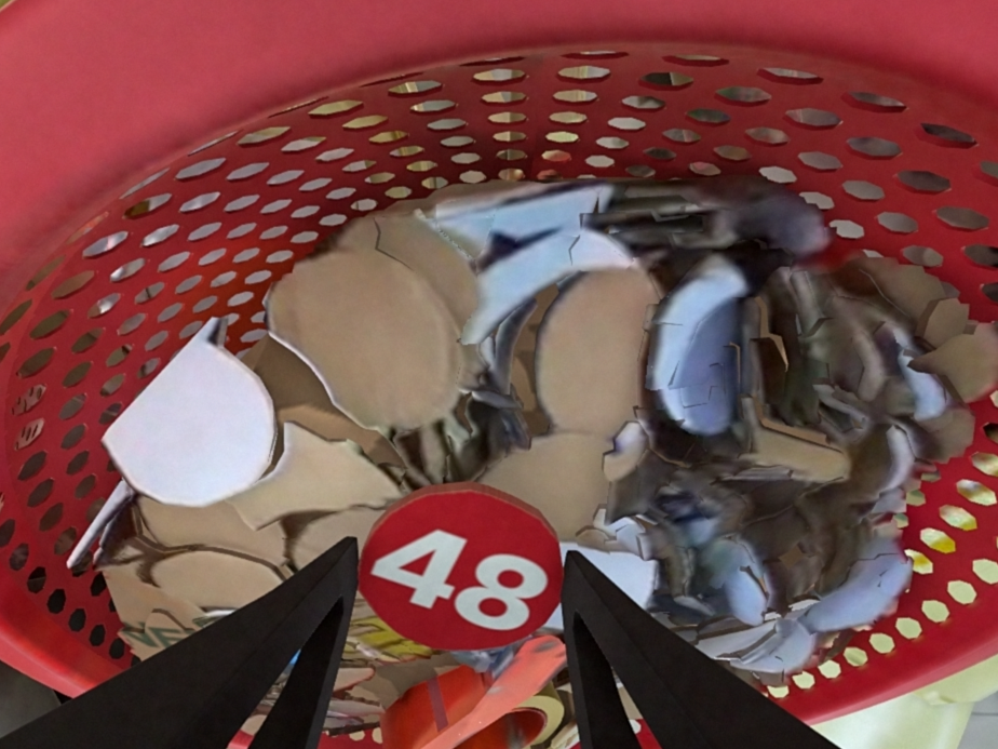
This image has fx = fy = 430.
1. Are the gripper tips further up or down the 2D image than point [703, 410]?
down
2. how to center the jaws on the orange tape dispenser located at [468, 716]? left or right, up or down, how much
0.003 metres to the right, then 0.153 metres down
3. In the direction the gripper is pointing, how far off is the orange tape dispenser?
0.049 metres
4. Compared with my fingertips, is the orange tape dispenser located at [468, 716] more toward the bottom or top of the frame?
bottom
